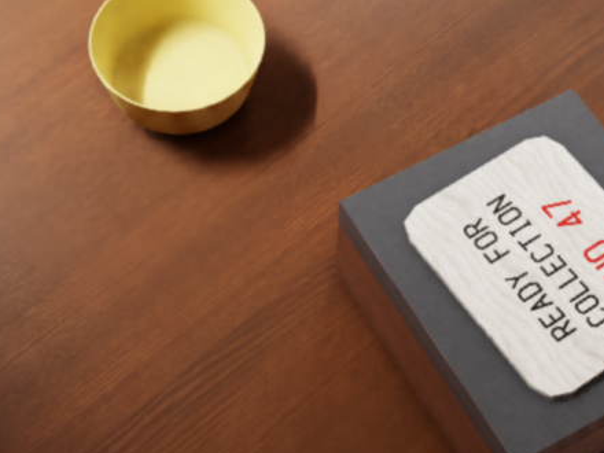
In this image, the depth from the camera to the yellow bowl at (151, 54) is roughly 977 millimeters.
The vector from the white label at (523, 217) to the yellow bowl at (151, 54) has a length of 311 millimeters.
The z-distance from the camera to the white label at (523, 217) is 814 millimeters.
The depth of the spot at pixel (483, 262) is 799 millimeters.
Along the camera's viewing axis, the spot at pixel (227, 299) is 885 millimeters out.
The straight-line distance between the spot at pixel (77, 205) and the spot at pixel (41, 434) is 163 millimeters.
